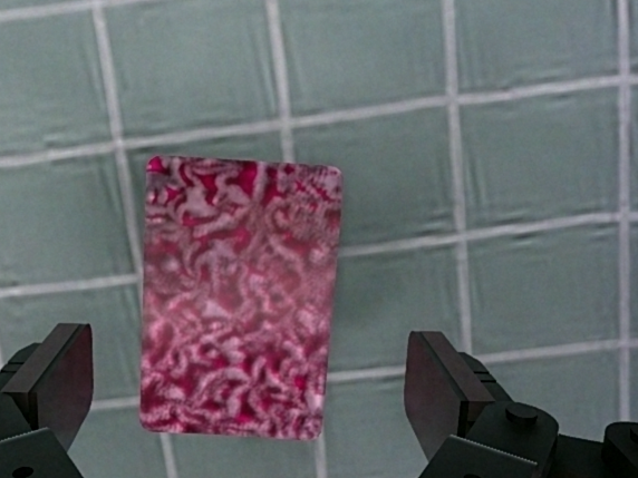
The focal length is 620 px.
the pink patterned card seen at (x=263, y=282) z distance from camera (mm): 183
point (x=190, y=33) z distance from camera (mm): 166
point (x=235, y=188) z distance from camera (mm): 176
